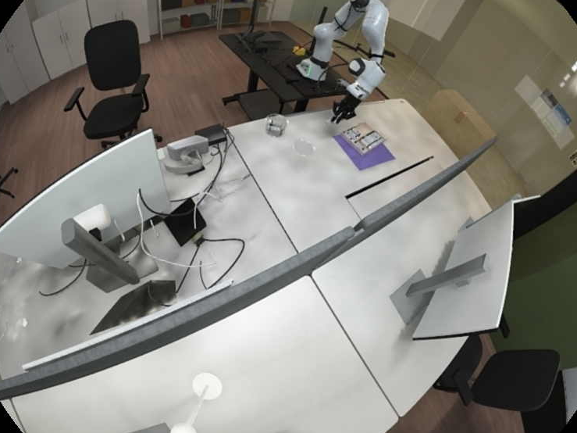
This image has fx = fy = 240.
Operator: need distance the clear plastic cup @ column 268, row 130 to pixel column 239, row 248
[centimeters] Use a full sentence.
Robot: distance from the clear plastic cup @ column 268, row 130 to pixel column 239, row 248 is roughly 61.0 centimetres
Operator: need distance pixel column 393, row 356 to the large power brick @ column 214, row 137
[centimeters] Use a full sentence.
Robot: distance from pixel column 393, row 356 to the large power brick @ column 214, row 137 is roughly 125.6 centimetres
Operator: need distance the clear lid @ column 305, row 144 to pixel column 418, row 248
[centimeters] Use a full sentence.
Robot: distance from the clear lid @ column 305, row 144 to pixel column 418, row 248 is roughly 77.8 centimetres
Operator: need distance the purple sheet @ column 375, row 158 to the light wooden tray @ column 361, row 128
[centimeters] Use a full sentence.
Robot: distance from the purple sheet @ column 375, row 158 to the light wooden tray @ column 361, row 128 is roughly 23.7 centimetres
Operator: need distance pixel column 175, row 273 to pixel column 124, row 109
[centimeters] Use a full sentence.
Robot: distance from pixel column 175, row 273 to pixel column 124, row 109 is roughly 142.2 centimetres
